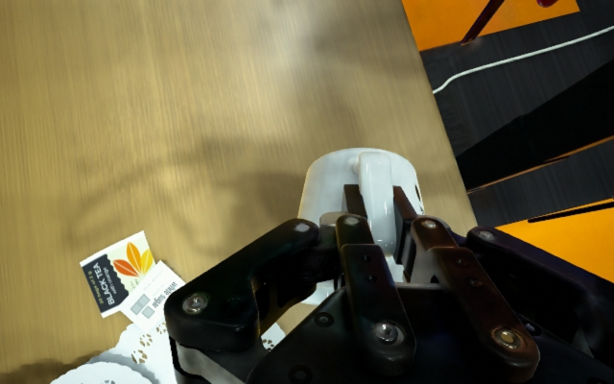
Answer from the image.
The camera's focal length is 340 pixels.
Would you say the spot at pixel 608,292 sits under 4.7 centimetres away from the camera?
no

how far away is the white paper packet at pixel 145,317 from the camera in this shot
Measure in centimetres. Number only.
30.3

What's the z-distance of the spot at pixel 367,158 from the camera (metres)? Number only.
0.162

